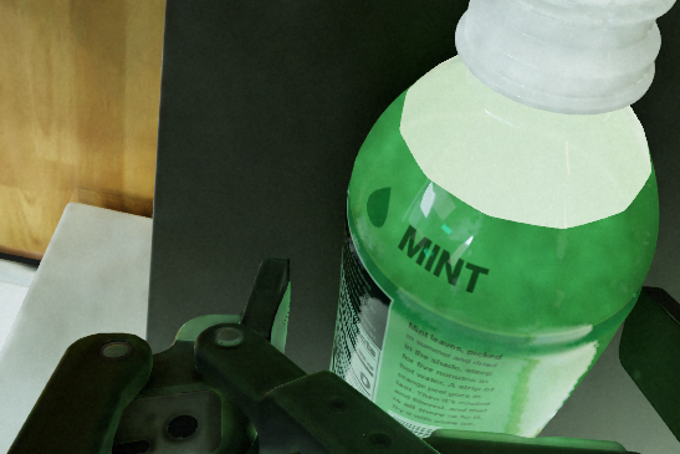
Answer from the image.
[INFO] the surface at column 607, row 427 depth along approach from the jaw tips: 0.100 m
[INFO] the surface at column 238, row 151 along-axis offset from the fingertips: 0.012 m
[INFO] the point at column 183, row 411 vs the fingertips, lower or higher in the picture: lower
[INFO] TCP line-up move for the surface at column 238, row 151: left: 0.058 m, up: 0.035 m
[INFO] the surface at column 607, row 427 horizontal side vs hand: right
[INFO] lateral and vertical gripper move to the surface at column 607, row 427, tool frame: right: 0.098 m, down: 0.122 m
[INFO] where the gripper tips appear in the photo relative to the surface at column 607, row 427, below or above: above
